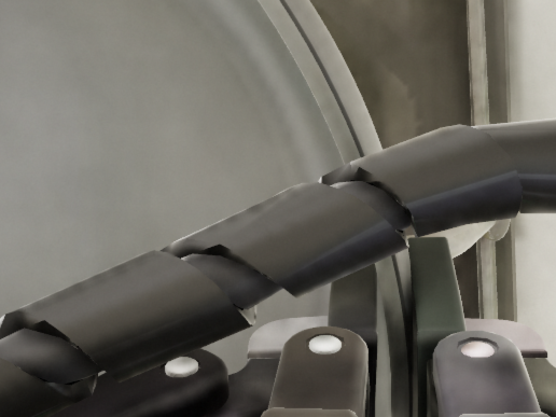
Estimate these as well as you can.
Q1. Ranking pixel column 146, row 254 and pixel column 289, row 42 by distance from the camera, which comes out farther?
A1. Pixel column 289, row 42.

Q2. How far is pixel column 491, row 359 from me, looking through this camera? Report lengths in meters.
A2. 0.157m.

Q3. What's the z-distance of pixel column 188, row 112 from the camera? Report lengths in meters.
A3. 0.234m.

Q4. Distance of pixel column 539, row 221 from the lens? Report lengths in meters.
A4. 0.261m.

